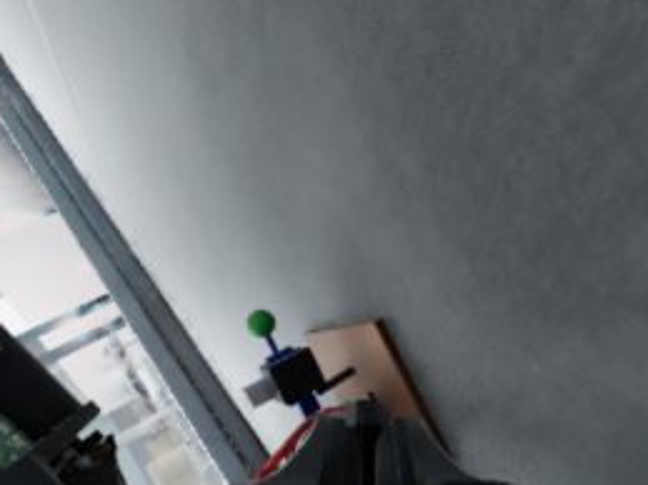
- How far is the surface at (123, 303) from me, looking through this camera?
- 108 cm
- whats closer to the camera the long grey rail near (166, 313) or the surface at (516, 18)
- the surface at (516, 18)
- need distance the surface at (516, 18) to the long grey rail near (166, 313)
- 101 cm
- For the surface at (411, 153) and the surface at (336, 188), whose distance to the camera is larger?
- the surface at (336, 188)
